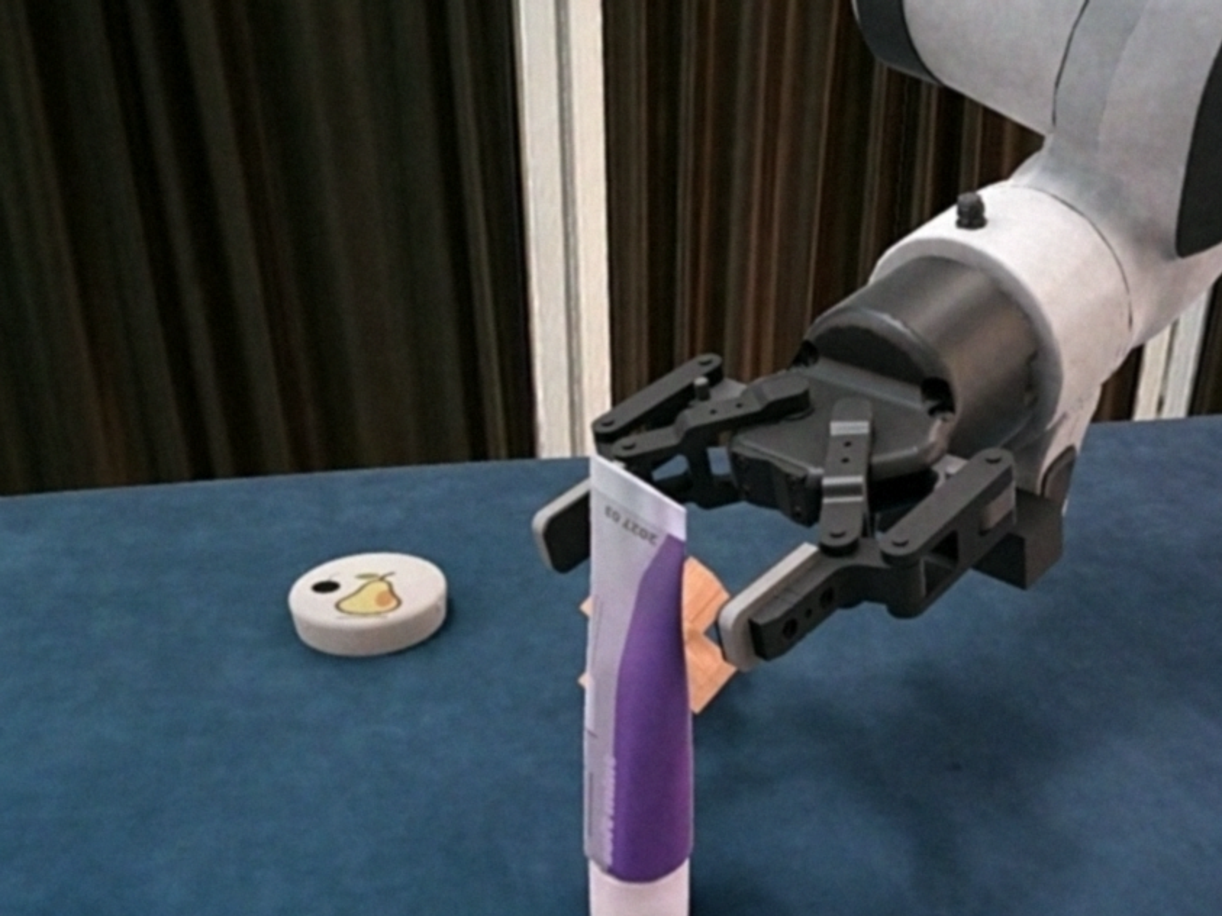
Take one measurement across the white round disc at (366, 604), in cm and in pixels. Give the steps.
Real size ≈ 6.9 cm
Endpoints: (293, 615), (446, 593)
Size in the image = √((446 − 293)² + (615 − 593)²) = 155 px
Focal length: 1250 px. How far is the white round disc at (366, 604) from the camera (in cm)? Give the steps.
Distance from the camera = focal length × real size / size in the image = 1250 × 6.9 / 155 = 55.6 cm
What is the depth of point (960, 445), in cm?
41.1
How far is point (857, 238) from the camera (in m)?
0.983
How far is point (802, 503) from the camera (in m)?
0.398
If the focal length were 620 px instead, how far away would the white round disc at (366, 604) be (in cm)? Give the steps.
Distance from the camera = focal length × real size / size in the image = 620 × 6.9 / 155 = 27.6 cm
